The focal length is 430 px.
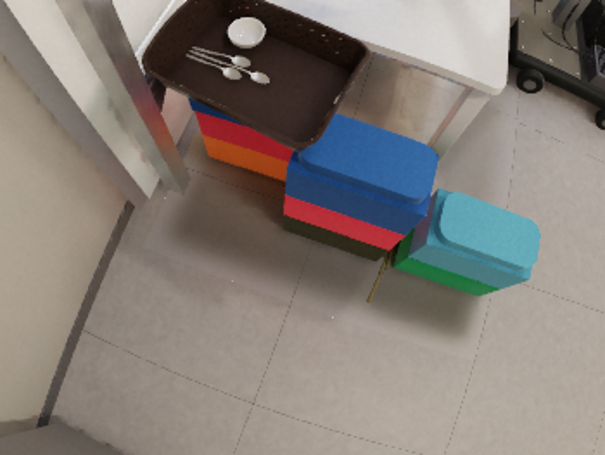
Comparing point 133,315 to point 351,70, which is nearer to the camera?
point 351,70

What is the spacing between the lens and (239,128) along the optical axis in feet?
3.632

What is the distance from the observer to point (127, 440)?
1103mm

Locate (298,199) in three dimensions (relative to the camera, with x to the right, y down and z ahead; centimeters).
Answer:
(-1.0, -6.5, 101.9)

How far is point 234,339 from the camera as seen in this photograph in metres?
1.212

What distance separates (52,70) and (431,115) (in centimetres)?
121.9

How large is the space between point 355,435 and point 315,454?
4.96 inches

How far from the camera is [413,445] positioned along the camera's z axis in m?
1.155

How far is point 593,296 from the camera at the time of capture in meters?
1.311

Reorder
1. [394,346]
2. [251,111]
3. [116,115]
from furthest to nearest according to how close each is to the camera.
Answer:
[394,346] > [116,115] > [251,111]

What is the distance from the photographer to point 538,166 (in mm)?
1434

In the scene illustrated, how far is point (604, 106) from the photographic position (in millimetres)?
1428

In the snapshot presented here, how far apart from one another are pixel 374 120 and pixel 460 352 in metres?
0.806

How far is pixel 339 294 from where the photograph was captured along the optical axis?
1267 mm

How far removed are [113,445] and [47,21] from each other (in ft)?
3.715

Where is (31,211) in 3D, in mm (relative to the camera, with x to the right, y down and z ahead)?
(-566, -28, 788)

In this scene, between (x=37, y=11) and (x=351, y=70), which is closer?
(x=37, y=11)
